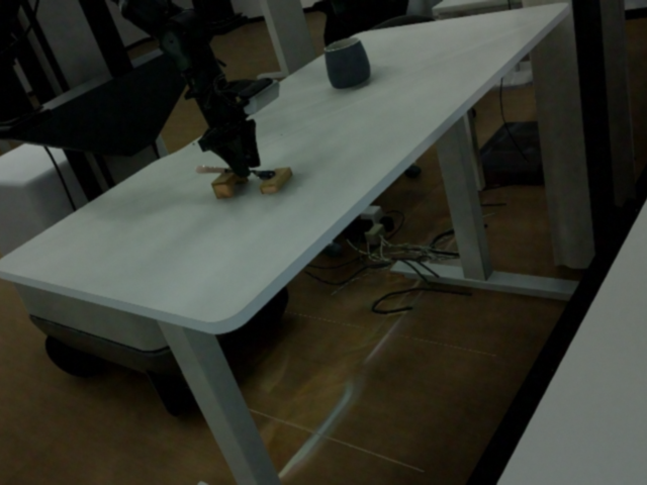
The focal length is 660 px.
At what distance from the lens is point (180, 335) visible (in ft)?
3.443

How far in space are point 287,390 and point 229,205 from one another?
873 millimetres

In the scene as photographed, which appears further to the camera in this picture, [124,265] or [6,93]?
[6,93]

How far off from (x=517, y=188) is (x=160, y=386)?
1.435 m

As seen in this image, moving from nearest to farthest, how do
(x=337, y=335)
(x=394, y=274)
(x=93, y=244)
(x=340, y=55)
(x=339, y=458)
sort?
1. (x=93, y=244)
2. (x=340, y=55)
3. (x=339, y=458)
4. (x=337, y=335)
5. (x=394, y=274)

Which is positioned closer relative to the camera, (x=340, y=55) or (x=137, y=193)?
(x=137, y=193)

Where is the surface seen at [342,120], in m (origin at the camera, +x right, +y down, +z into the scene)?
(0.035, -0.229, 1.237)

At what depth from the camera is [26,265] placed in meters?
1.062

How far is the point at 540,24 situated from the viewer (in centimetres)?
140.9

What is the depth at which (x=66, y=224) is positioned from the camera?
1.176 m

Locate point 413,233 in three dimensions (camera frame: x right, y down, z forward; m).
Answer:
(0.317, -0.030, 2.313)

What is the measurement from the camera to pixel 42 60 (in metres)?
1.507

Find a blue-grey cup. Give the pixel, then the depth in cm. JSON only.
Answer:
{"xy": [340, 61], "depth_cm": 136.8}

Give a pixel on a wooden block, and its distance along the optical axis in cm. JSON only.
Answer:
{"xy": [280, 179], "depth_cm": 103.4}

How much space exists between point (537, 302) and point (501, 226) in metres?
0.442

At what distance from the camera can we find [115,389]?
2.002 m

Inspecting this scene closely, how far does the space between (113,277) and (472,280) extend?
1230 mm

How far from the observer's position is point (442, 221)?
233.1cm

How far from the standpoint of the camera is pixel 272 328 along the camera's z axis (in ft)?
6.725
